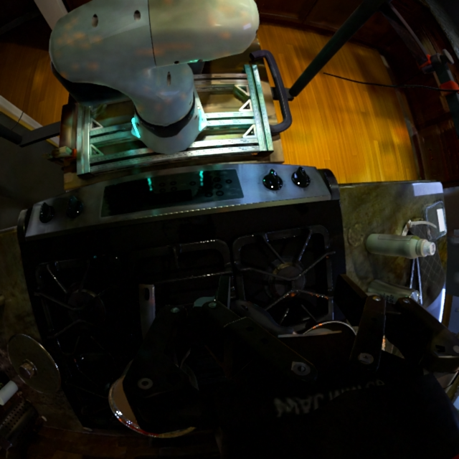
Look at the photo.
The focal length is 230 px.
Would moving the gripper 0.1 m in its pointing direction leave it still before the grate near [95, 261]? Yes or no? yes
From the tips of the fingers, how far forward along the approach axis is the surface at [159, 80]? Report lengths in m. 0.162 m
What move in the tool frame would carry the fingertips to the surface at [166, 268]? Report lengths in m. left: 0.180 m, then down: 0.109 m, then forward: 0.277 m
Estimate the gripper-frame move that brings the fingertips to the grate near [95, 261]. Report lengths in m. left: 0.313 m, then down: 0.078 m, then forward: 0.219 m
